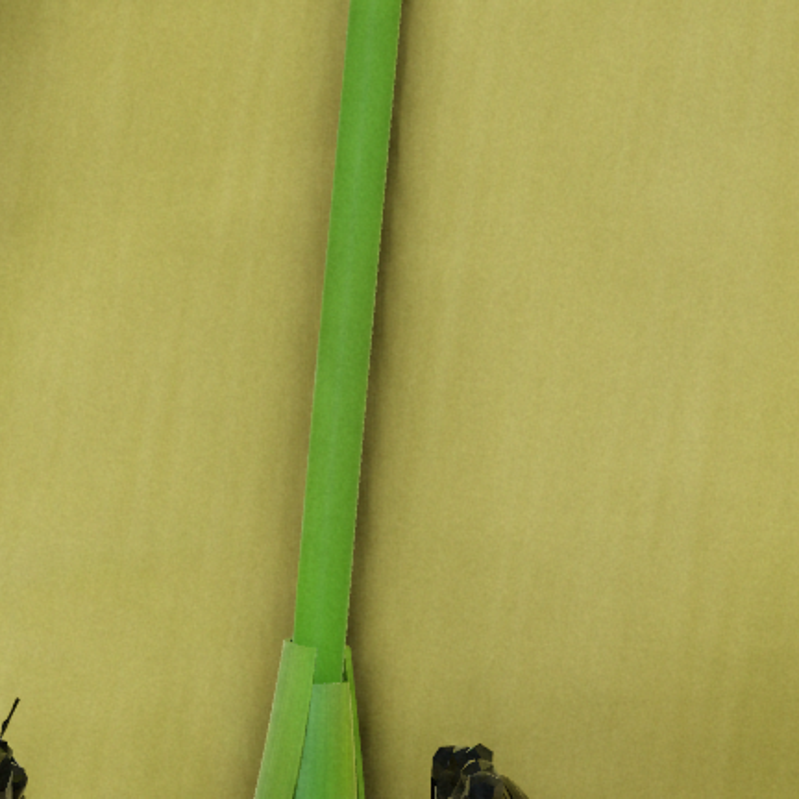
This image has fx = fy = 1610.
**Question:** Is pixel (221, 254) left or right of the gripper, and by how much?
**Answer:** About 0.004 m to the left, I think.

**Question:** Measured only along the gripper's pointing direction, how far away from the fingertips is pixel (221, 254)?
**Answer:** Roughly 0.082 m.

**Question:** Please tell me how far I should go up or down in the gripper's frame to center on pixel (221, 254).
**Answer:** Estimate: 0.003 m up.

